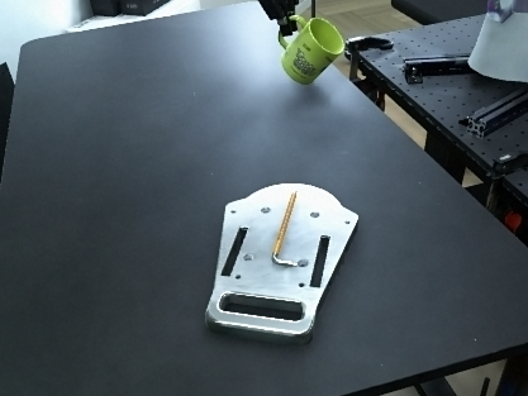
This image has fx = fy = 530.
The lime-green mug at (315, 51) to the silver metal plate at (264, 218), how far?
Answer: about 16.9 in
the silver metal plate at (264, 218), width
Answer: about 6.1 in
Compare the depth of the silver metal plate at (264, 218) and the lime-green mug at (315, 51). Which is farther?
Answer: the lime-green mug
